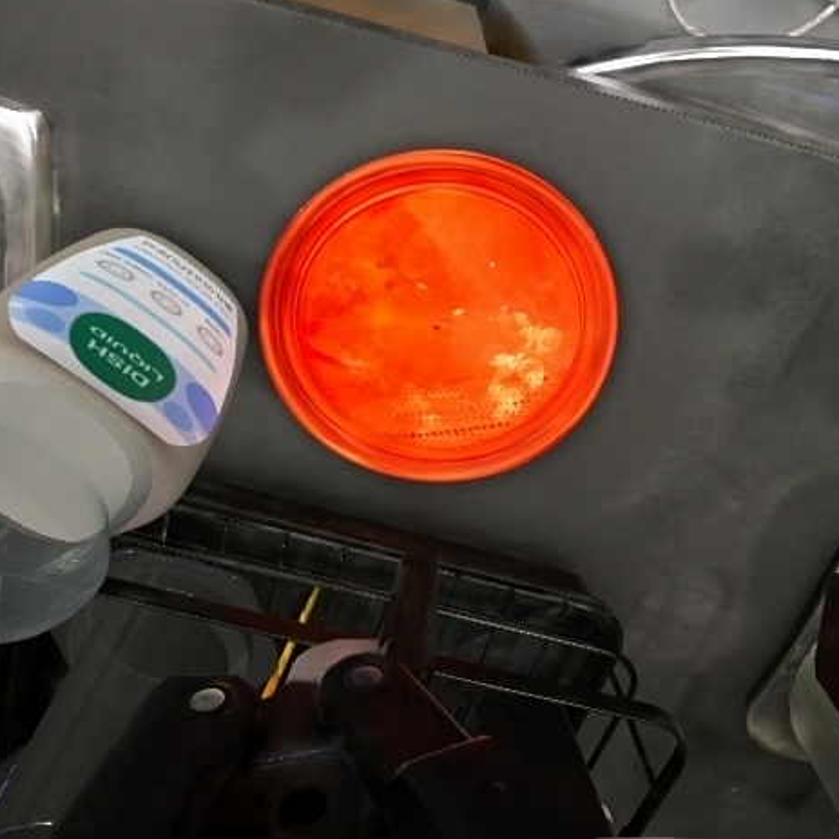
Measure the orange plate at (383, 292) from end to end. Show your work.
Physical size ~ 16.0 cm
Edge pixels: (259, 316), (617, 316)
Size in pixels = 617 - 259 = 358 px
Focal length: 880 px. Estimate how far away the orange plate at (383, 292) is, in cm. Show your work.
Depth = focal length * physical size / size in pixels = 880 * 16.0 / 358 = 39.3 cm
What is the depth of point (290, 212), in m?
0.378
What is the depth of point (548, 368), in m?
0.411
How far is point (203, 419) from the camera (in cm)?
31.9
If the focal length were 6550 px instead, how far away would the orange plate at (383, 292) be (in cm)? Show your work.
Depth = focal length * physical size / size in pixels = 6550 * 16.0 / 358 = 292.7 cm
